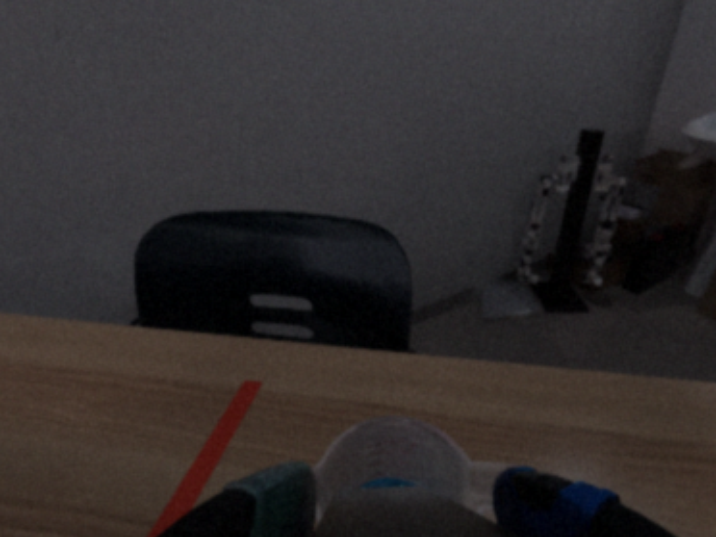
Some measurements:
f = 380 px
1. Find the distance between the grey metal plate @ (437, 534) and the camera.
Approx. 0.086 meters.
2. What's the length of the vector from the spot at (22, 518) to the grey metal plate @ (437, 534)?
Approx. 0.372 meters.
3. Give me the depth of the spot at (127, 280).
Approx. 1.018 meters.
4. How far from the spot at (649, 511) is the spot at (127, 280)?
Approx. 1.097 meters.
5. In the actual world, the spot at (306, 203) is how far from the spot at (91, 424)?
Approx. 0.848 meters.
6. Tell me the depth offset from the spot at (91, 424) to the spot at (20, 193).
Approx. 0.454 meters.
